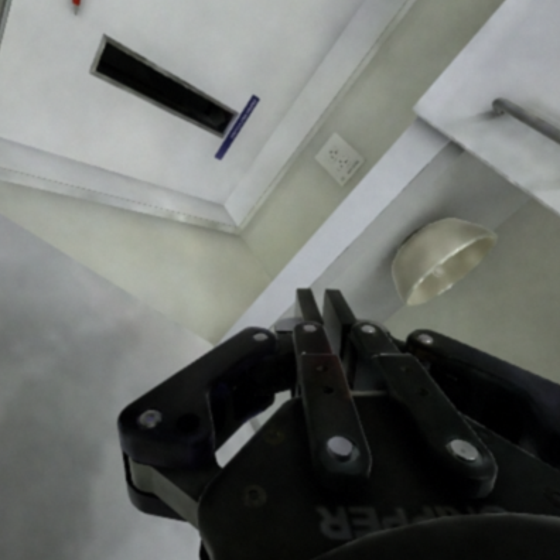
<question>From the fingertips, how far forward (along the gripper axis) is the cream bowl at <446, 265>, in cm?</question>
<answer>30.5 centimeters</answer>
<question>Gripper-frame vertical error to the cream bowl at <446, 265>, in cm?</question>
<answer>down: 8.7 centimeters</answer>
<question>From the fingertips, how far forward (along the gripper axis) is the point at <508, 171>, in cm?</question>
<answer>17.0 centimeters</answer>
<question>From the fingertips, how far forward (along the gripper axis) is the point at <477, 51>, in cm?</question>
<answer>23.8 centimeters</answer>
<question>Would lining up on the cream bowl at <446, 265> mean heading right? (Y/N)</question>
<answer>Y</answer>
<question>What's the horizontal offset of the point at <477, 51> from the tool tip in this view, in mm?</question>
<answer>right: 185 millimeters</answer>
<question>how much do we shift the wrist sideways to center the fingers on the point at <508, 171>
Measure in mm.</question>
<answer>right: 197 millimeters</answer>
